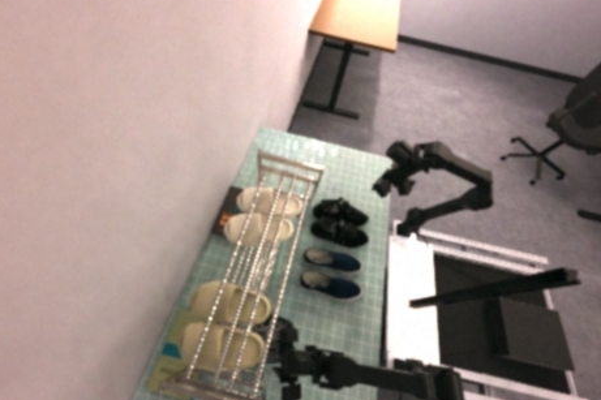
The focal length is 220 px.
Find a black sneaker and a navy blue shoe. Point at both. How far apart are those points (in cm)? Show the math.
Black sneaker: at (325, 232), depth ≈ 99.0 cm
Navy blue shoe: at (355, 267), depth ≈ 95.4 cm
Difference across the image ≈ 19.4 cm
Depth difference = 99.0 - 95.4 = 3.6 cm
Total distance = √(difference across the image² + depth difference²) = √(19.4² + 3.6²) = 19.7 cm
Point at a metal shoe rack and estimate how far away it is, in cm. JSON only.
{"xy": [222, 398], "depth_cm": 44.1}
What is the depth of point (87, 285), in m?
0.451
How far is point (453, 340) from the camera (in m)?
0.943
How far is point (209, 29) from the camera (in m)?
0.595
